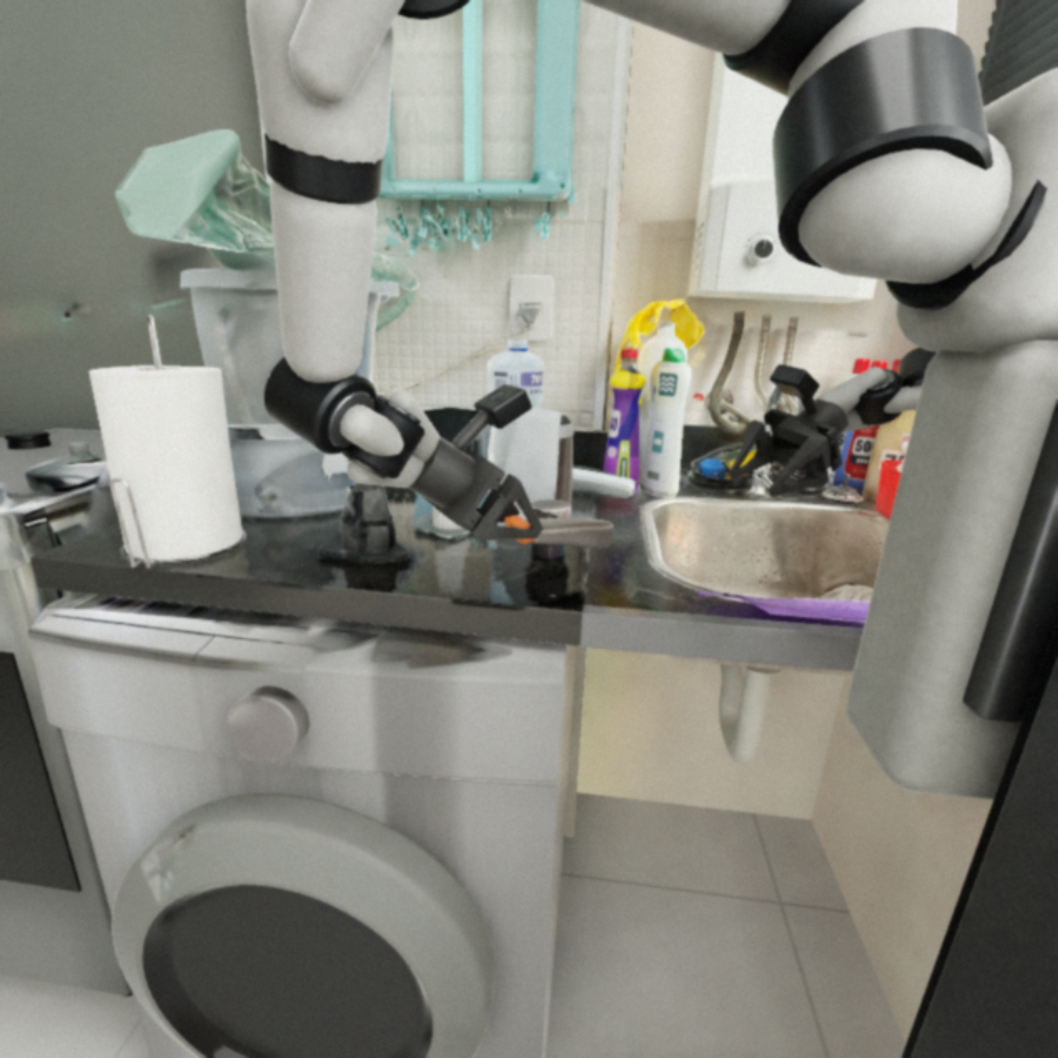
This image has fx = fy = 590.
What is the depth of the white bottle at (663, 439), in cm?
102.8
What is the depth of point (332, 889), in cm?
61.7
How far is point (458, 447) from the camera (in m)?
0.556
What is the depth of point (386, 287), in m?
0.821
